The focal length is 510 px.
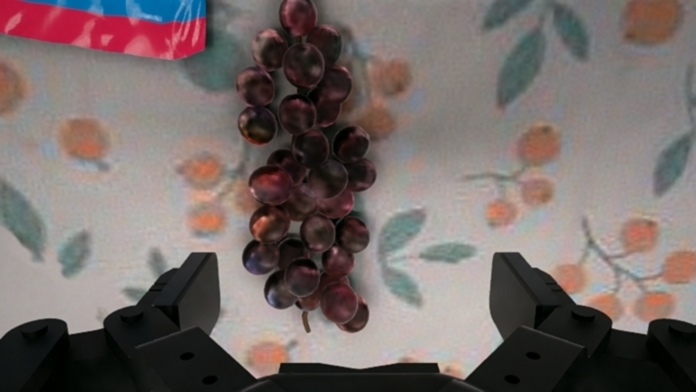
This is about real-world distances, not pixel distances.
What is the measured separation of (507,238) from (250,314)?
0.488ft

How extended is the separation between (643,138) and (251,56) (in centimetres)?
20.3

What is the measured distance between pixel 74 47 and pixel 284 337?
0.186 meters

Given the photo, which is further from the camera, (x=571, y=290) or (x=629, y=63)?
(x=571, y=290)

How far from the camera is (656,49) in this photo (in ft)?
0.826

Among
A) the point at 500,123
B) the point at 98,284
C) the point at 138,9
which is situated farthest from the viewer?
the point at 98,284

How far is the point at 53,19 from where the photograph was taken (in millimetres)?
239

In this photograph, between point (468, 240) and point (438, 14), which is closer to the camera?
point (438, 14)

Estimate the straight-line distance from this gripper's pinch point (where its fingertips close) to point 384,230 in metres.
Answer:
0.112

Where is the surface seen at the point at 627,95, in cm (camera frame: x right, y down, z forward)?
(14.0, -5.0, 25.8)

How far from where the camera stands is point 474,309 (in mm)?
290

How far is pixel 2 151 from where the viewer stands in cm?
26.4

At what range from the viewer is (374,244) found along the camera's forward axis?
279mm

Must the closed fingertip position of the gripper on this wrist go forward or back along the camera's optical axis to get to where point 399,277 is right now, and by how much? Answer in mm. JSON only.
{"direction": "forward", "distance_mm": 117}

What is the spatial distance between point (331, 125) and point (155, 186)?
0.098m

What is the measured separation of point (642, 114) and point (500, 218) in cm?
8.7

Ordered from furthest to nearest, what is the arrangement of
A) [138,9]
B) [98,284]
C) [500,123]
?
1. [98,284]
2. [500,123]
3. [138,9]

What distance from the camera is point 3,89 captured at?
256 millimetres

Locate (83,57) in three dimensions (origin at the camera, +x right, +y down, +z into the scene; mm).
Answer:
(-129, -68, 252)

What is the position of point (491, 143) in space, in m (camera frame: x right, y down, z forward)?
(0.074, -0.027, 0.264)

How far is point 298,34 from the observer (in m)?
0.236

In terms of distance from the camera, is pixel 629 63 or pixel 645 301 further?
pixel 645 301

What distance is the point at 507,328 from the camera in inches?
5.70

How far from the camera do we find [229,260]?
0.281 m

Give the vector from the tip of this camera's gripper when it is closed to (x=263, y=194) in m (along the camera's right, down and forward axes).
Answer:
(-0.042, -0.025, 0.074)

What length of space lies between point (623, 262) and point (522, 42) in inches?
5.25

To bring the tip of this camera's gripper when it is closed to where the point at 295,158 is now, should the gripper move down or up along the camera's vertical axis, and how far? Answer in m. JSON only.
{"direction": "up", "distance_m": 0.043}
